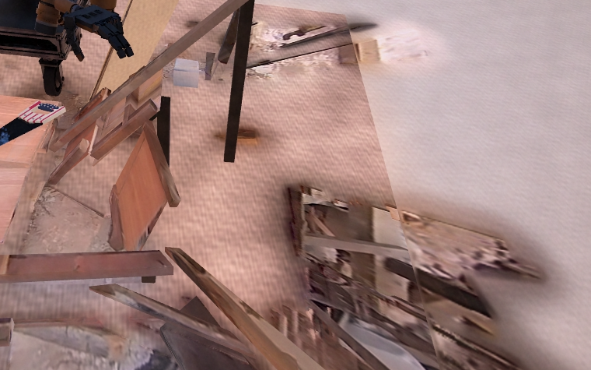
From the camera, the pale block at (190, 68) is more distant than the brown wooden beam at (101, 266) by 0.94 metres.
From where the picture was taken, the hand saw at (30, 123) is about 2.20 metres away.
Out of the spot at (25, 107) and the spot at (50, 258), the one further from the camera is the spot at (25, 107).
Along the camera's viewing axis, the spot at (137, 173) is 2.00 metres out.
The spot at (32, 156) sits 2.08 metres from the camera.
